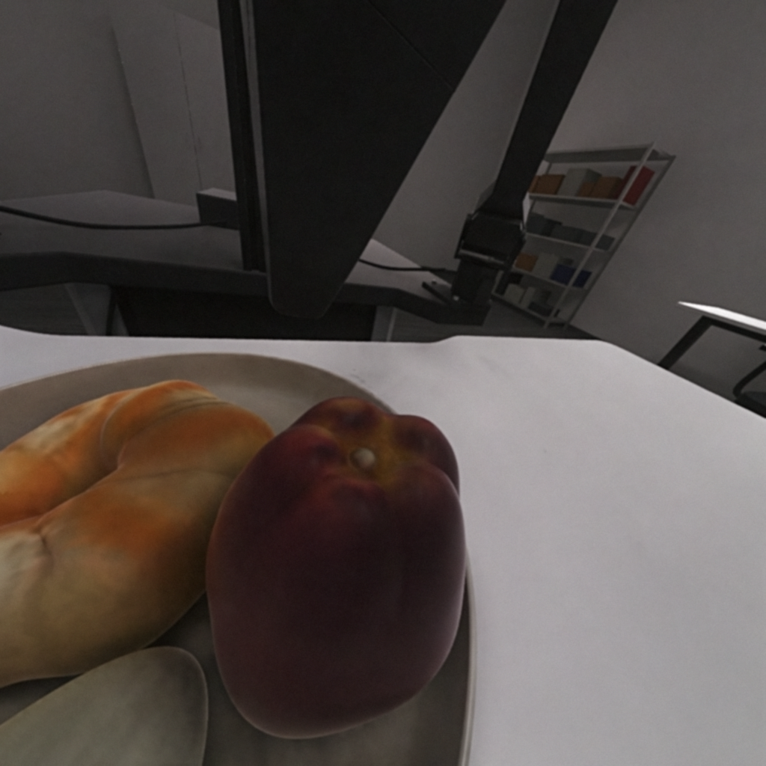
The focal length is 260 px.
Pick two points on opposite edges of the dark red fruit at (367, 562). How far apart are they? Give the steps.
Physical size ≈ 6.0 cm
Edge pixels: (205, 579), (465, 552)
Apparent size = sqrt((465 - 205)^2 + (579 - 552)^2) = 261 px
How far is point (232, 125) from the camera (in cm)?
26.9
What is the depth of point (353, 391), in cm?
16.7
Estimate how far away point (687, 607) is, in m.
0.127
